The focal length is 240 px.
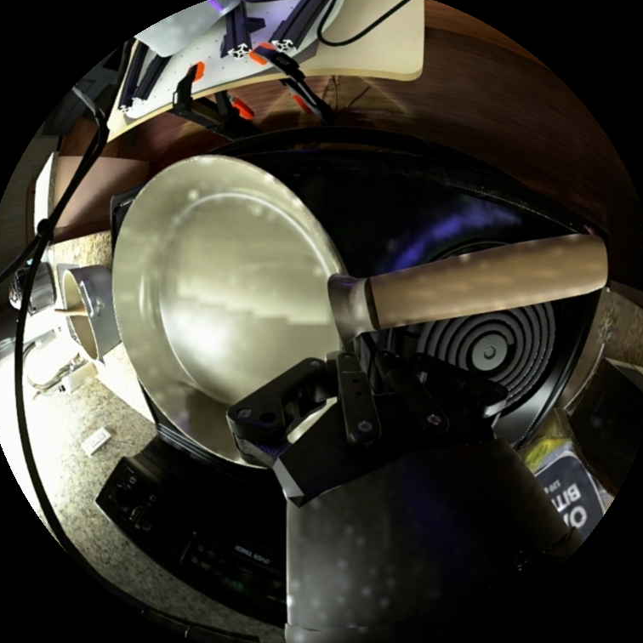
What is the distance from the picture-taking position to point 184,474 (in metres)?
0.401

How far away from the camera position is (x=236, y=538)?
0.894ft

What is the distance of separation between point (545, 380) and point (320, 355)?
0.285m

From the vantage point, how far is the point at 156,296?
0.245m

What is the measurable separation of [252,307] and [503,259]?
7.44 inches

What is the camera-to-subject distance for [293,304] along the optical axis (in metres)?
0.190

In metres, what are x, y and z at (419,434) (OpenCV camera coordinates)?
(0.034, 0.039, 0.071)

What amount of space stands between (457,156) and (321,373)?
28.6cm

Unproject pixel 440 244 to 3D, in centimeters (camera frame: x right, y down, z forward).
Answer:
(10.7, -6.9, 18.7)

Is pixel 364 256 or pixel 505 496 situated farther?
pixel 364 256

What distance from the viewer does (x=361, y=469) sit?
62 millimetres

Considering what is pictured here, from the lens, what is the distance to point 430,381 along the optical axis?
0.122 m

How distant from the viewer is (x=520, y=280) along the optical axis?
0.267ft

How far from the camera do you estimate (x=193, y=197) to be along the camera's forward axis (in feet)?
0.590

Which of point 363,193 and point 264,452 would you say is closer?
point 264,452

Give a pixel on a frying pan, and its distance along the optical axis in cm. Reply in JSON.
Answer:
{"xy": [281, 293], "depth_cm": 19.1}

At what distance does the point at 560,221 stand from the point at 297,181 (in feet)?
0.898

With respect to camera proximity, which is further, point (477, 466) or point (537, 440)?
point (537, 440)
